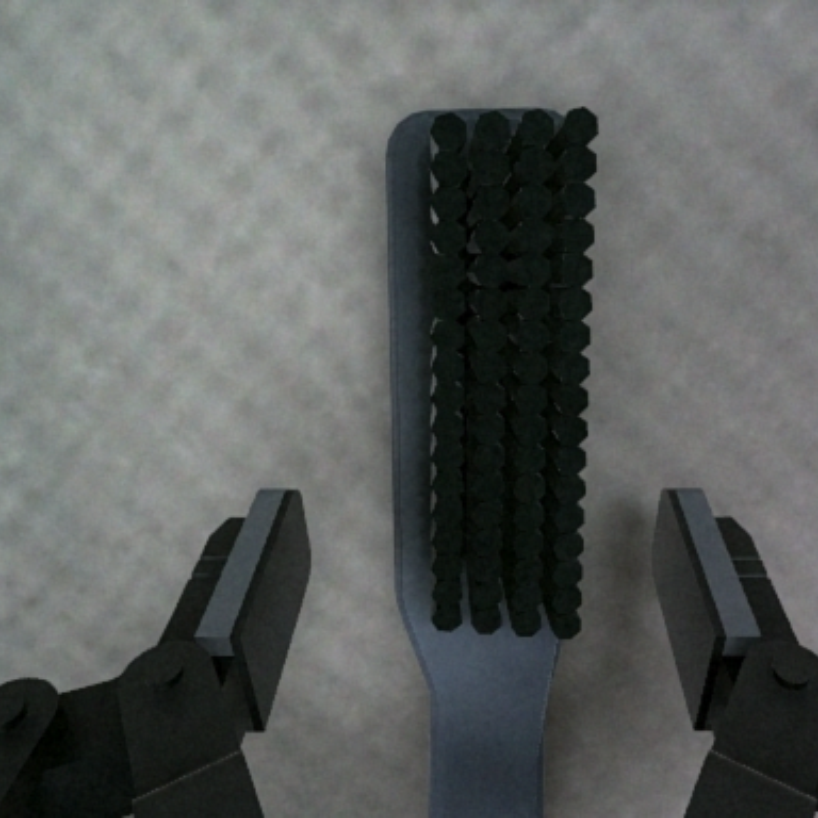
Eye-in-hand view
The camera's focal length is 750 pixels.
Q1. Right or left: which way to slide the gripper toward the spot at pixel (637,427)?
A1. right

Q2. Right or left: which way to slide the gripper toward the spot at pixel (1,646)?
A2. left

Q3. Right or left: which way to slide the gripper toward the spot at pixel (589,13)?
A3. right

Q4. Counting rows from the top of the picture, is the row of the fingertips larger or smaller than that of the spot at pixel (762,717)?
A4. smaller

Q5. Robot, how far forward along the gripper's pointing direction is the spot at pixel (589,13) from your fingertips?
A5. 4.4 centimetres

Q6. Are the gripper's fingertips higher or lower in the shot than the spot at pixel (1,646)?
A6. higher

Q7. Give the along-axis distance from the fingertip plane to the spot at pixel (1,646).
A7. 0.8 centimetres

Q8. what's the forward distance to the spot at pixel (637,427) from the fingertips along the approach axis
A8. 2.2 centimetres

